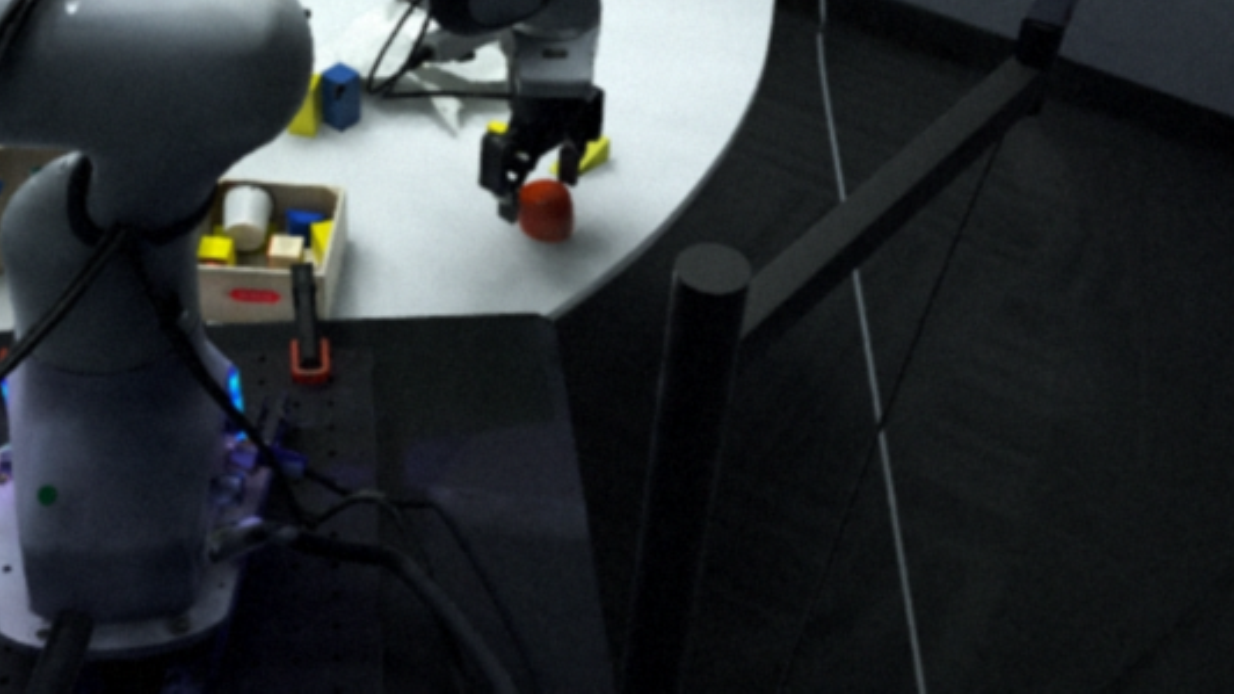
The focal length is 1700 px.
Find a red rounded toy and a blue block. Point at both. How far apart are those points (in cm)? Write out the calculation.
Red rounded toy: at (546, 221), depth ≈ 162.6 cm
Blue block: at (335, 112), depth ≈ 174.9 cm
Gap in the image plane ≈ 24.8 cm
Depth gap = 174.9 - 162.6 = 12.3 cm
Distance = sqrt(gap in the image plane^2 + depth gap^2) = sqrt(24.8^2 + 12.3^2) = 27.7 cm
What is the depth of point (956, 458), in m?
2.422
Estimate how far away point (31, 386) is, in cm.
101.6
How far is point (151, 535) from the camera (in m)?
1.004
